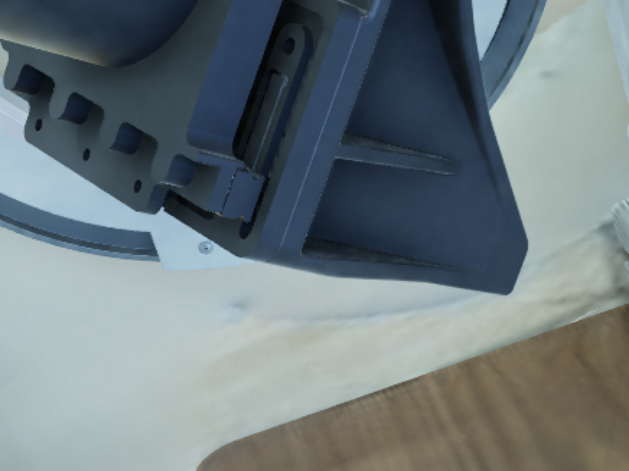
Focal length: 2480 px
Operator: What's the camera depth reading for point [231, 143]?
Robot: The camera is 44.8 centimetres from point [231, 143].
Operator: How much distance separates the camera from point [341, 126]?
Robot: Roughly 45.0 centimetres.
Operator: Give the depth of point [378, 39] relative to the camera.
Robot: Point [378, 39] sits about 47.1 centimetres away.
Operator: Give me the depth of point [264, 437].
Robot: Maybe 89.2 centimetres.
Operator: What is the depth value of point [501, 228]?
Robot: It's about 50.7 centimetres away.
